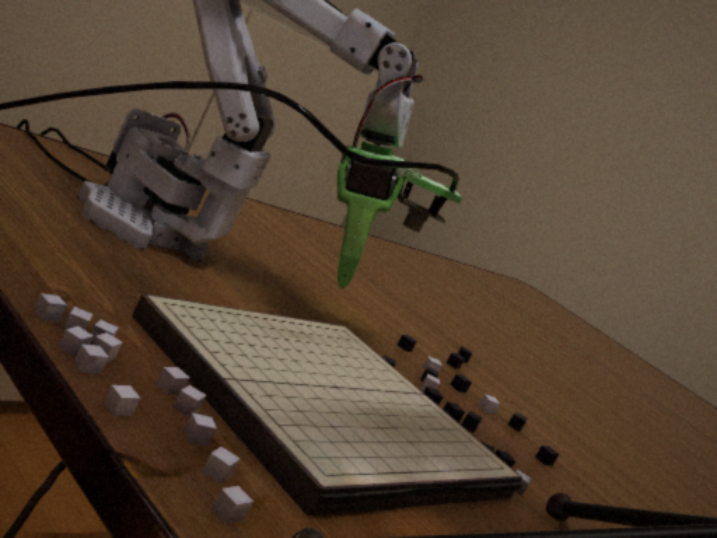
Operator: Given pixel (657, 217) and the white cube at pixel (186, 399), return the one closer to the camera.
Robot: Of pixel (657, 217) and the white cube at pixel (186, 399), the shallower in depth is the white cube at pixel (186, 399).
Operator: Which is closer to the camera if you compare the game board at pixel (369, 422) and pixel (293, 147)?
Robot: The nearer to the camera, of the game board at pixel (369, 422) and pixel (293, 147), is the game board at pixel (369, 422).
Operator: From the camera, how far is pixel (126, 109) in m?
Robot: Pixel (126, 109) is at a depth of 1.55 meters.
Operator: depth from camera for pixel (614, 149)
Measure in m.
Robot: Along the camera's viewing axis, pixel (614, 149) is 2.06 meters out.
